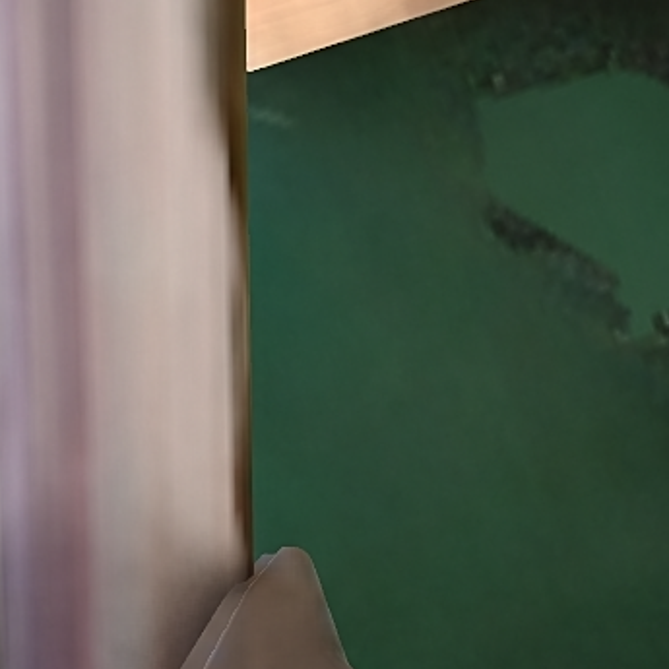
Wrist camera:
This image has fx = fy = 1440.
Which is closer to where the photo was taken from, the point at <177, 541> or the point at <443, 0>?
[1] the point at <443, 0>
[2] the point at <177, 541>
[2] the point at <177, 541>
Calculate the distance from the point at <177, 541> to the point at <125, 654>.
0.7 centimetres
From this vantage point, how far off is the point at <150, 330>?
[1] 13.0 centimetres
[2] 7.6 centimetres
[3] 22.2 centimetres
[2] 7.6 centimetres
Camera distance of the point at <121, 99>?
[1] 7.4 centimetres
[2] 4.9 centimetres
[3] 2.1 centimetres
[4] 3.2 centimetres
[1] 7.4 centimetres
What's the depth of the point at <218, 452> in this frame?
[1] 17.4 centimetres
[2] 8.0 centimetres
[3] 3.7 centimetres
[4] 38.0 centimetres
[2] 8.0 centimetres
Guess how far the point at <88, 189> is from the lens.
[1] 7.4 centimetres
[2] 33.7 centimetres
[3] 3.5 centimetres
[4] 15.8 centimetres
[1] 7.4 centimetres
